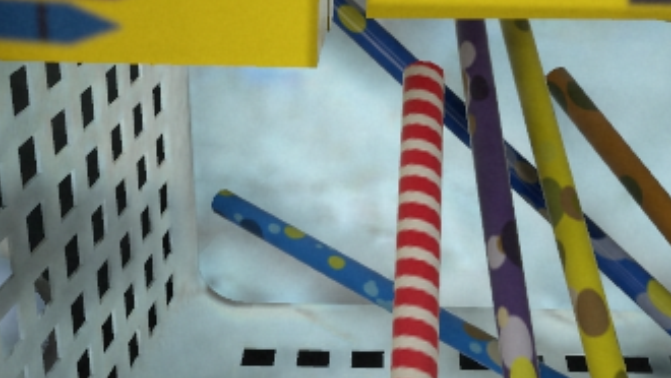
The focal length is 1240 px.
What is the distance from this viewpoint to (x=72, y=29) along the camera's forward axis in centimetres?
16.4

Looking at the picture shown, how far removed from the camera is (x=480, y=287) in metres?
0.338

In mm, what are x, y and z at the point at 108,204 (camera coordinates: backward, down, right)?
(-257, 3, -46)

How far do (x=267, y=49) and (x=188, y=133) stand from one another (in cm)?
15.9

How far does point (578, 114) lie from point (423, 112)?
98 millimetres

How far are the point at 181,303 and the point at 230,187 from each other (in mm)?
33

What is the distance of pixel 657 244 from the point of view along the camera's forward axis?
1.088ft

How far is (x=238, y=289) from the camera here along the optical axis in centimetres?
34.0

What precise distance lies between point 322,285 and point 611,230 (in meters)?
0.080

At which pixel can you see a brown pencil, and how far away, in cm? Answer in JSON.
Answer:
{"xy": [596, 137], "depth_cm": 28.6}

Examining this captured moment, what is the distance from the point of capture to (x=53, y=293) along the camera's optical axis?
0.228 meters

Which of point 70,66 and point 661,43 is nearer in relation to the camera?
point 70,66

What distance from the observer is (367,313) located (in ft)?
1.102

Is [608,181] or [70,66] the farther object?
[608,181]

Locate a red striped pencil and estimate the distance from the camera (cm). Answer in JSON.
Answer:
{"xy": [421, 346], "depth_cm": 17.8}

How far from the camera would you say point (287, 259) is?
33.6 centimetres

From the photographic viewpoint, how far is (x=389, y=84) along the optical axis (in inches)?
12.49

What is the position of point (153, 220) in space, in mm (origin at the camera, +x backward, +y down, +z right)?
(-291, 7, -42)
